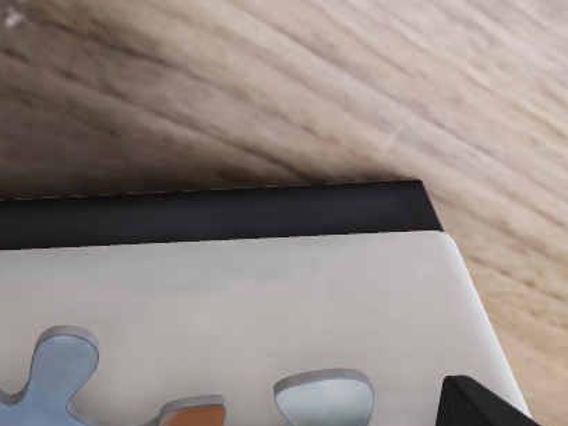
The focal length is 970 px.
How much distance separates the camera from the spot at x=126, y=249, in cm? Looks like 17.6 centimetres.
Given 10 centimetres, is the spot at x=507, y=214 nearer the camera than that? Nope
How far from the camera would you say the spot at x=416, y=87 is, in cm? The camera is 19.2 centimetres from the spot at x=416, y=87.
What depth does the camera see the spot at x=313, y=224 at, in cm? It's about 18.7 centimetres away.
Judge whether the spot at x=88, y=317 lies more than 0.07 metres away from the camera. Yep
